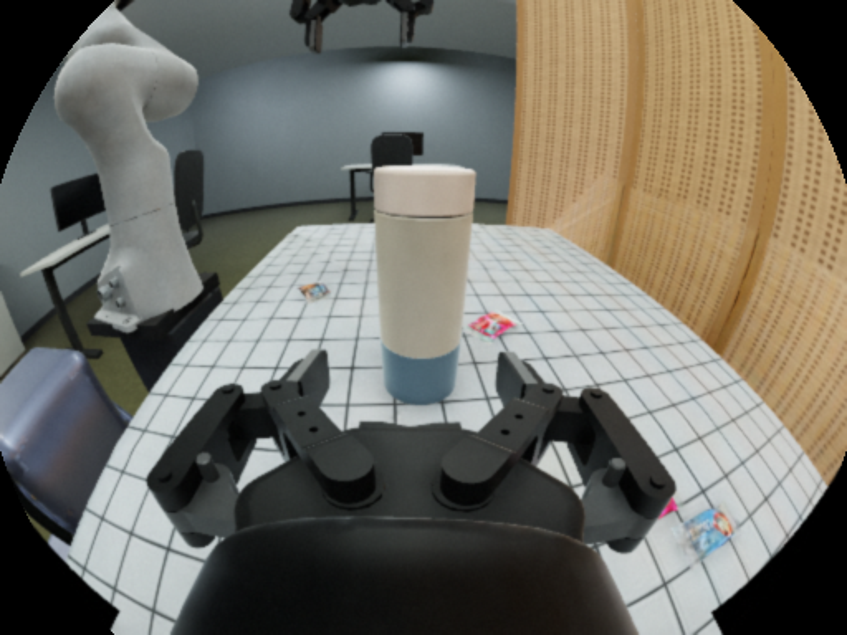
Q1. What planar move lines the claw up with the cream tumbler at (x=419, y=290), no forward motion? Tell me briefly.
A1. Correction is 0.4 centimeters to the right and 3.1 centimeters up.

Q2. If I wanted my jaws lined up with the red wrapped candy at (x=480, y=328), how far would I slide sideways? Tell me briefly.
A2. 7.1 centimeters to the right, approximately.

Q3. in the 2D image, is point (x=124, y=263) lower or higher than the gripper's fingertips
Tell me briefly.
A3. Point (x=124, y=263) is higher in the 2D image.

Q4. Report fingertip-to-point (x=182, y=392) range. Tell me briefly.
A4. I estimate 24.2 centimeters.

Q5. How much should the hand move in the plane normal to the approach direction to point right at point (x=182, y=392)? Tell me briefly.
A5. You'd move 22.6 centimeters to the left and 6.6 centimeters down.

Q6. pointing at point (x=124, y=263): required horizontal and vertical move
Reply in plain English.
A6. Needs 37.9 centimeters to the left and 6.2 centimeters up to point at point (x=124, y=263).

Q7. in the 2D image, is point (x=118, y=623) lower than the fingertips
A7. Yes.

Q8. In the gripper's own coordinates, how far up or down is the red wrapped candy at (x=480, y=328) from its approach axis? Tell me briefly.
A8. Shift 3.5 centimeters down.

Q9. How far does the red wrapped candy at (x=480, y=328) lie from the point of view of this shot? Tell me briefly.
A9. That's 32.8 centimeters.

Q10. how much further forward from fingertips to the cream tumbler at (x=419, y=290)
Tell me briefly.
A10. 3.9 centimeters.

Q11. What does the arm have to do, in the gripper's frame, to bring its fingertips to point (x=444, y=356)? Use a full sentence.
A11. Go 2.1 centimeters to the right, 2.0 centimeters down and 5.7 centimeters forward.

